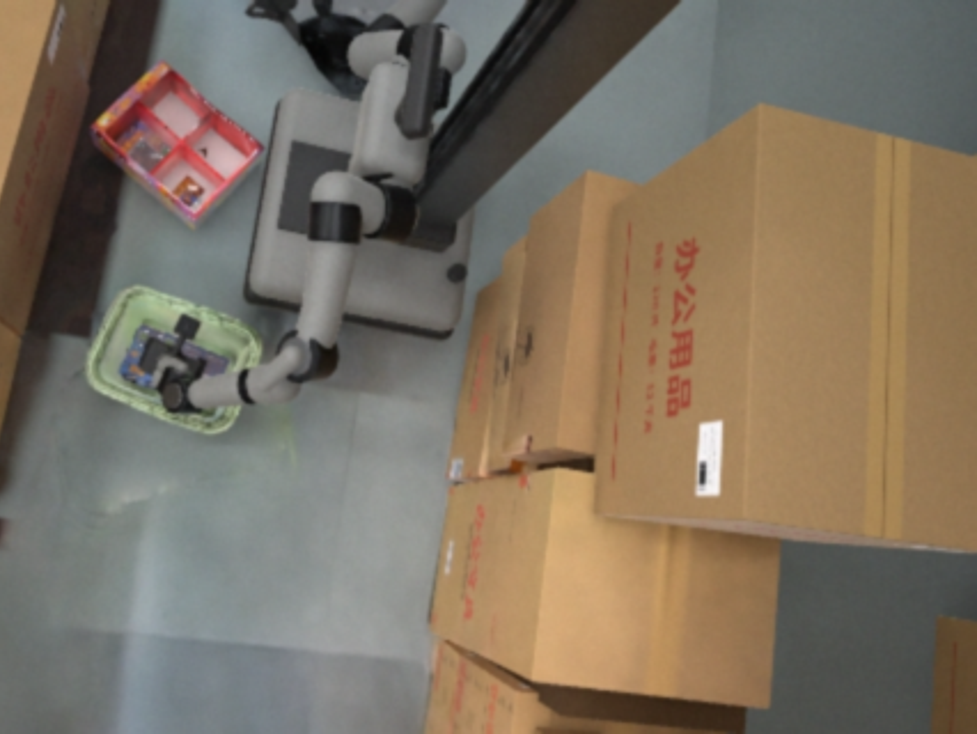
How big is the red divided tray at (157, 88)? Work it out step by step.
True size ~ 30.8 cm
Opposite edges: (121, 96), (231, 190)
Apparent size = sqrt((231 - 121)**2 + (190 - 96)**2) = 145 px
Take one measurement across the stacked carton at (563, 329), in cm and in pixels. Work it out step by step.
True size ~ 52.6 cm
Opposite edges: (541, 463), (591, 169)
Apparent size = sqrt((591 - 541)**2 + (463 - 169)**2) = 298 px
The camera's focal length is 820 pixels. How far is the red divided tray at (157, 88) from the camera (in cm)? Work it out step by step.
Distance = focal length * true size / apparent size = 820 * 30.8 / 145 = 174.2 cm
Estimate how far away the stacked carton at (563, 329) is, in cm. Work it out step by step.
Distance = focal length * true size / apparent size = 820 * 52.6 / 298 = 144.7 cm
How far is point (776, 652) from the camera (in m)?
2.091
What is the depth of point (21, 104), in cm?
143.8
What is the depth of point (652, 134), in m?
2.210
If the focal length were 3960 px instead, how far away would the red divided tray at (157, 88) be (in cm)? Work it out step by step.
Distance = focal length * true size / apparent size = 3960 * 30.8 / 145 = 841.2 cm
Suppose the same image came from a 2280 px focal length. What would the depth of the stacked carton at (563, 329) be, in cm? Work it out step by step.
Distance = focal length * true size / apparent size = 2280 * 52.6 / 298 = 402.4 cm
